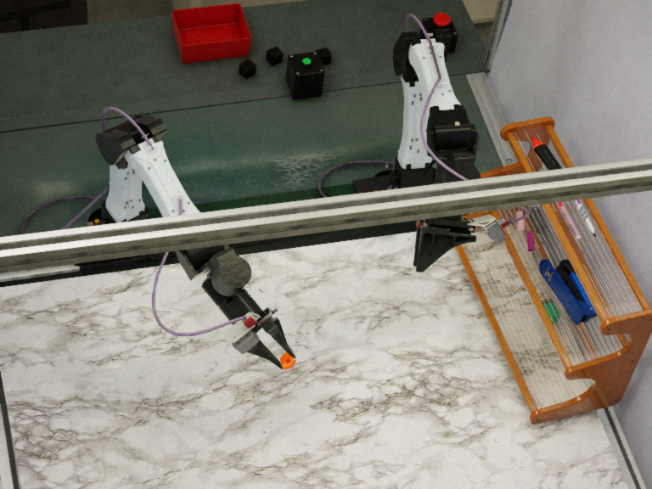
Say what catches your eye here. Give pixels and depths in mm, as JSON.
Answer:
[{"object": "red tray", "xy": [215, 35], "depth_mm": 3404}, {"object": "black marker", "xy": [541, 147], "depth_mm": 2853}, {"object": "black button box", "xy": [304, 81], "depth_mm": 3264}]

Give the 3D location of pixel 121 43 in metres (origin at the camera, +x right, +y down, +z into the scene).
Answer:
(-0.463, -0.456, 3.363)

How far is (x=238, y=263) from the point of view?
2531 millimetres

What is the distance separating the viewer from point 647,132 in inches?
105.41

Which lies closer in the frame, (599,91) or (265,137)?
(599,91)

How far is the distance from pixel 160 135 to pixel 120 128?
0.089 meters

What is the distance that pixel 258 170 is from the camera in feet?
10.385

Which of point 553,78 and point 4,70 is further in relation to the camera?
point 4,70

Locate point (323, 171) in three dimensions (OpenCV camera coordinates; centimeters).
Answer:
(-0.5, -15.8, 318.2)

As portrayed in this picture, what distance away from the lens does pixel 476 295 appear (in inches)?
117.49

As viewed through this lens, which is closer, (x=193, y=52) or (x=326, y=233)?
(x=326, y=233)

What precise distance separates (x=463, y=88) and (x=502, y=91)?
0.294 ft

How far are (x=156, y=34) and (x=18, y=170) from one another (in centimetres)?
50.7

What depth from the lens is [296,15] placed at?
11.417ft

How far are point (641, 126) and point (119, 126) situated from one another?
3.103 ft

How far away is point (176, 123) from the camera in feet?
10.593

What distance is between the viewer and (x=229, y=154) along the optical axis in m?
3.187

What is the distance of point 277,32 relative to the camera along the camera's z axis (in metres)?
3.436
